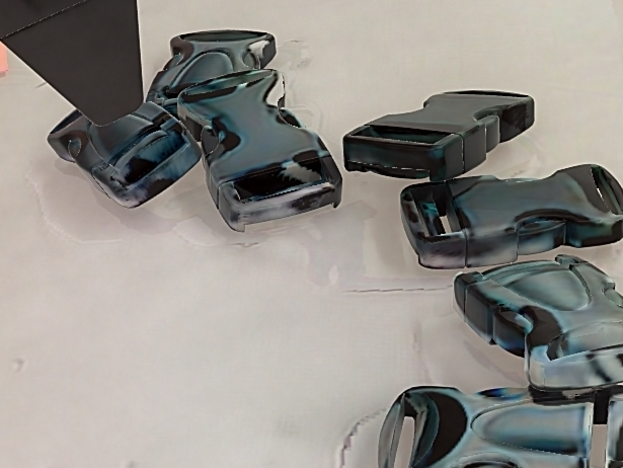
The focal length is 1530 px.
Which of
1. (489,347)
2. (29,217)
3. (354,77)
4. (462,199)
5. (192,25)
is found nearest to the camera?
(489,347)

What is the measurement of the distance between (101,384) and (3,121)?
11.7cm

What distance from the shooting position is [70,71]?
0.301 m

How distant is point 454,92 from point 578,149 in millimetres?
33

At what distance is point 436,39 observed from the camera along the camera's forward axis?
0.408 meters

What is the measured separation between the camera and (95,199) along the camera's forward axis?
0.362 metres

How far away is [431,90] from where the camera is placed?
386 mm

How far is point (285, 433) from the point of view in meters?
0.285

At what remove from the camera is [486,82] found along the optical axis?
387 millimetres

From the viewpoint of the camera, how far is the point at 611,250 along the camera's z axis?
0.325m

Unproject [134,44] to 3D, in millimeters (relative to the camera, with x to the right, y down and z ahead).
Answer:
(-35, -37, 304)

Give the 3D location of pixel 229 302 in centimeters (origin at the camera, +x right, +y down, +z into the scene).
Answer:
(-1.7, 1.4, 32.2)

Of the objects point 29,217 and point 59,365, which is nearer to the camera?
point 59,365

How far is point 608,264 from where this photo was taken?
1.052 ft

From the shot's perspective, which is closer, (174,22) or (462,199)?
(462,199)

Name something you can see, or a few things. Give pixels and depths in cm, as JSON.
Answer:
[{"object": "black plastic buckle", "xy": [143, 161], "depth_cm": 34.3}, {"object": "loose black buckle", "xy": [501, 229], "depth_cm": 31.8}]

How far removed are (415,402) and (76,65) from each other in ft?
0.306

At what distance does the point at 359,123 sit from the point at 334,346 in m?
0.087
